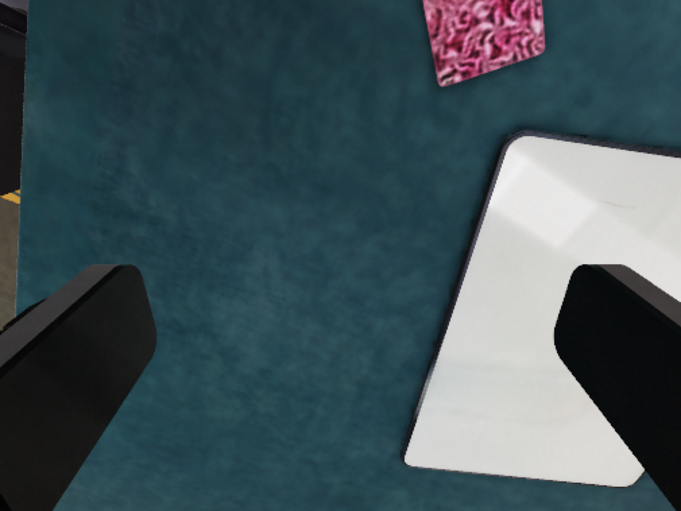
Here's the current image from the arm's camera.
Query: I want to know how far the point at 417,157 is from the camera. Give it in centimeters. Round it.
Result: I'd say 22 centimeters.
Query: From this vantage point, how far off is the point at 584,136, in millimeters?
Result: Roughly 215 millimeters from the viewpoint.
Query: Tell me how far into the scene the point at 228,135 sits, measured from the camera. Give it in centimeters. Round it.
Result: It's roughly 22 centimeters from the lens.
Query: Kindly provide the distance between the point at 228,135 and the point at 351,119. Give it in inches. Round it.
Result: They're about 3 inches apart.
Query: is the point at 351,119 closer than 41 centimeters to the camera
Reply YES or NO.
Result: YES.
